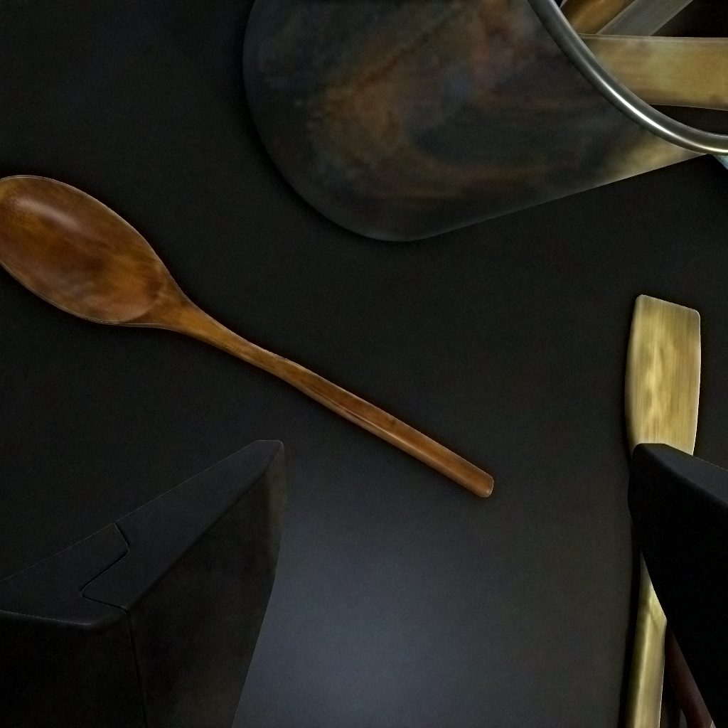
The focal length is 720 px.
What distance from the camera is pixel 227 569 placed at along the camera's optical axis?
0.081m

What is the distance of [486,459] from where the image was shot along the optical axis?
1.095 feet

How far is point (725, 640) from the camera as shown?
0.264 feet

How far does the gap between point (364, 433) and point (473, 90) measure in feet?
0.520

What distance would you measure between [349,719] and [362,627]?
0.037 meters

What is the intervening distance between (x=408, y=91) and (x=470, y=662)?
9.78 inches

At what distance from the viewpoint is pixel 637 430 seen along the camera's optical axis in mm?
371

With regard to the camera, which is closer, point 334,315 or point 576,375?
point 334,315

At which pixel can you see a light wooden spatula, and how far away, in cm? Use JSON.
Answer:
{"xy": [660, 374], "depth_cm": 38.3}

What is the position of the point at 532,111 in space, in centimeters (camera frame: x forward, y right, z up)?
(17.9, 4.2, 6.3)

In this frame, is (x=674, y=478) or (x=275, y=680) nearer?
(x=674, y=478)

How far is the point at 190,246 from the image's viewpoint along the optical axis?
27.3 centimetres

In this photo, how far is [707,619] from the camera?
3.31 inches

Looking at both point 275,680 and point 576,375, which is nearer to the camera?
point 275,680

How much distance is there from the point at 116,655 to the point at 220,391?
22.2 cm

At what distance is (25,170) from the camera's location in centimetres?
24.7

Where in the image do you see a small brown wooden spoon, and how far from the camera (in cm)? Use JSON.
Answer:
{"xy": [49, 253], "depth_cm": 24.2}

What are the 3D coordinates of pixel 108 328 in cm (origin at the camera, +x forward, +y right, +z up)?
(25.8, -9.2, 1.3)

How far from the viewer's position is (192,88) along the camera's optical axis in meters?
0.275
